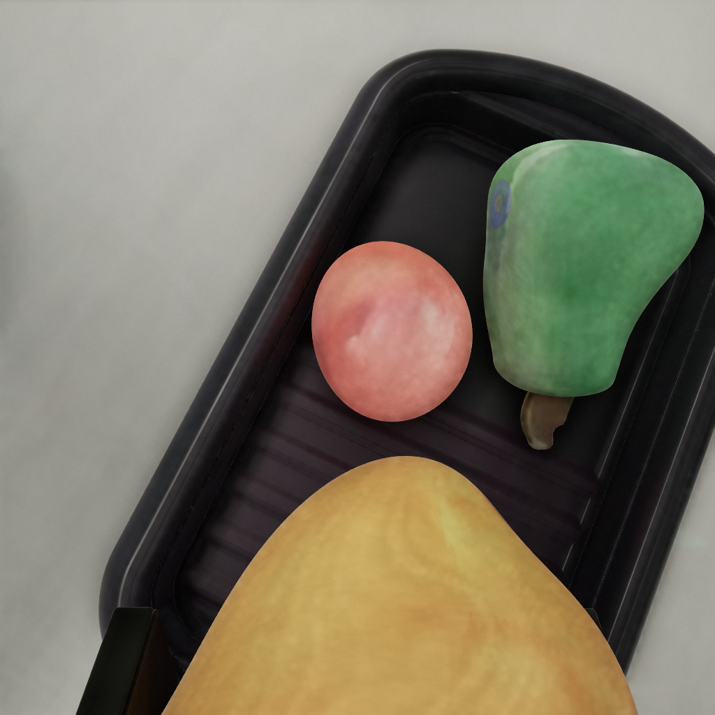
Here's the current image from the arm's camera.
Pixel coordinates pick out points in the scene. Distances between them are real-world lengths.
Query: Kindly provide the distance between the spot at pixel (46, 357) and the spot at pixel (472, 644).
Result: Roughly 20 cm.
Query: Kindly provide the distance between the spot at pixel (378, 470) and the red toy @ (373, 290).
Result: Roughly 9 cm.
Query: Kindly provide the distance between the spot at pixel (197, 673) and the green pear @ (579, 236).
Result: Roughly 15 cm.
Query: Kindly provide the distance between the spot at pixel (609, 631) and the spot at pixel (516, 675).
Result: Roughly 14 cm.
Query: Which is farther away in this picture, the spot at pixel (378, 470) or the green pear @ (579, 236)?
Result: The green pear @ (579, 236).
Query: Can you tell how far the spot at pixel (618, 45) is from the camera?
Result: Roughly 26 cm.
